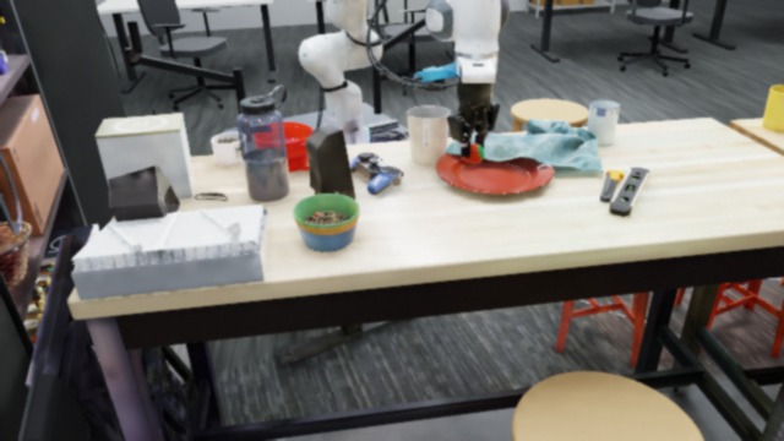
[INFO] range to the dark angular container located at <134, 197>: 108 cm
[INFO] estimated depth of the translucent water bottle located at <259, 140>: 117 cm
[INFO] line length the dark angular container located at <134, 197> to the translucent water bottle located at <259, 140>: 25 cm
[INFO] length estimate for the translucent water bottle located at <259, 140>: 18 cm
